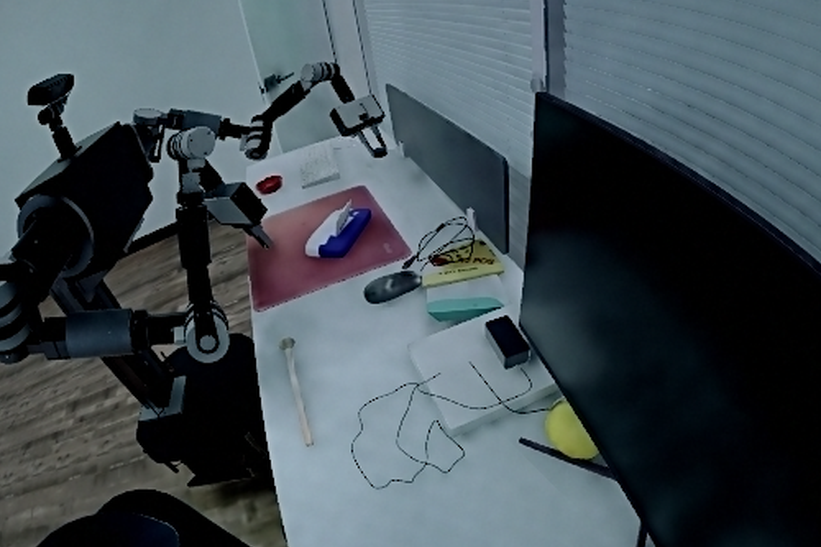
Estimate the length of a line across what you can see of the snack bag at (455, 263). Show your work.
True span ≈ 16.8 cm
Endpoints: (422, 270), (495, 255)
Span in the image = √((495 − 422)² + (270 − 255)²) = 75 px
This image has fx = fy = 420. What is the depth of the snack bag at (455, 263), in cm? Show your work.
Depth = focal length × true span ÷ span in the image = 420 × 16.8 ÷ 75 = 94.1 cm
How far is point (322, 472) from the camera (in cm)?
63.0
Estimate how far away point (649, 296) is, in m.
0.338
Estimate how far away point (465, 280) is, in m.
0.891
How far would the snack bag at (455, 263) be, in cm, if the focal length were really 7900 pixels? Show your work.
Depth = focal length × true span ÷ span in the image = 7900 × 16.8 ÷ 75 = 1769.6 cm
